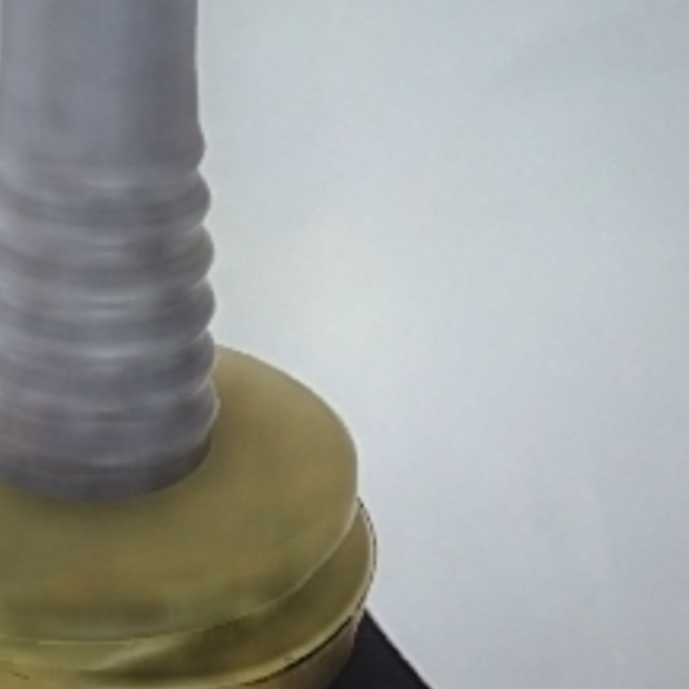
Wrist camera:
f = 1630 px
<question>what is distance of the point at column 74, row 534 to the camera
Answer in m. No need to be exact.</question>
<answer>0.10 m</answer>
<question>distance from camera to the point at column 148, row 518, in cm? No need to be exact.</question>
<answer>10 cm</answer>
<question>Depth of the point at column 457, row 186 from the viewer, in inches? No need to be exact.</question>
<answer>9 in</answer>
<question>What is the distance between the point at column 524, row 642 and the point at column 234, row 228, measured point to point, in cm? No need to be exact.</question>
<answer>9 cm</answer>
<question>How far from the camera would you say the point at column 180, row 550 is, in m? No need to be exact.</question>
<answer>0.10 m</answer>
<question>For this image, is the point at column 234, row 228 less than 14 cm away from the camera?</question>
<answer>No</answer>
